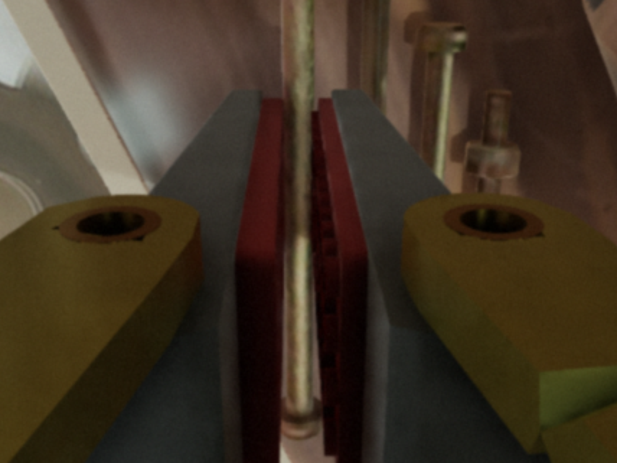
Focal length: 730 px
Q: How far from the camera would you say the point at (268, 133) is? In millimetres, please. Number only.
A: 86
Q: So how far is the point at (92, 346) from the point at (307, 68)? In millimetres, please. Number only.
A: 75
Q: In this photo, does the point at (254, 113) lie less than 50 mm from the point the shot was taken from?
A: No
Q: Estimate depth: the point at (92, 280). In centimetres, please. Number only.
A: 3.7
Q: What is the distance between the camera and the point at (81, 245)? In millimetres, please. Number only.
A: 41
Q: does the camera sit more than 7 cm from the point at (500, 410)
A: No
